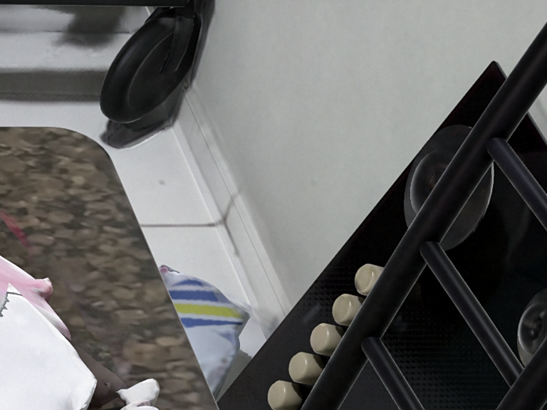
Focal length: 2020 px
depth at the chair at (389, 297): 1.47 m
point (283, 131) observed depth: 2.60 m
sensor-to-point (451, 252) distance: 2.01 m
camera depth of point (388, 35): 2.34 m
